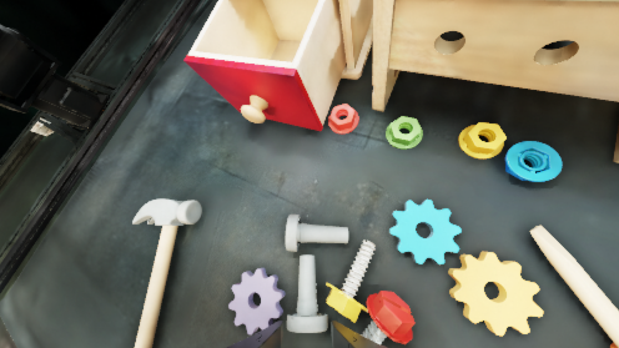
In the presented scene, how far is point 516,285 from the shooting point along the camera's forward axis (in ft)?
0.486

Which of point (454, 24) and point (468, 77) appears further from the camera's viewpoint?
point (468, 77)

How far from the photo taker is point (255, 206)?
22.9cm

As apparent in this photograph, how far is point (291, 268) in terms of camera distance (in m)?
0.199

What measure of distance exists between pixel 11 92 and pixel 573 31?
0.511 metres

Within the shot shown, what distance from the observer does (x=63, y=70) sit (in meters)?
0.416

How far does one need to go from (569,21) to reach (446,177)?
0.387 feet

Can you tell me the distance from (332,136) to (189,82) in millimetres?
257

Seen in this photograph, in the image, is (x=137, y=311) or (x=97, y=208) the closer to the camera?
(x=137, y=311)

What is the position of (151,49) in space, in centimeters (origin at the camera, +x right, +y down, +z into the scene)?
(-27.1, -21.5, 34.7)

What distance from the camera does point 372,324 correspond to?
15.8 cm

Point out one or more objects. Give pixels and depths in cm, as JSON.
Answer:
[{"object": "blue nut", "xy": [543, 155], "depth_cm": 16.7}, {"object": "green nut", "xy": [414, 134], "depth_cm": 19.5}, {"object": "purple gear", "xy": [250, 318], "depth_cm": 18.6}, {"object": "hammer", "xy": [157, 212], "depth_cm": 22.5}, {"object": "yellow headed bolt", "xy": [351, 306], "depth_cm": 15.2}, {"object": "nail", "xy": [306, 311], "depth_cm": 16.3}]

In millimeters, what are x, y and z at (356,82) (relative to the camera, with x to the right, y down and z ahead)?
(56, -109, 244)

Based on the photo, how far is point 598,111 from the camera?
17.5cm

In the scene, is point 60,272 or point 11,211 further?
point 11,211

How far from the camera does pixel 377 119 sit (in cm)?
22.4

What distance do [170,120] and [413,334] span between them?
0.386 meters

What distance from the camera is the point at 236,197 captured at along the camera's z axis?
238mm
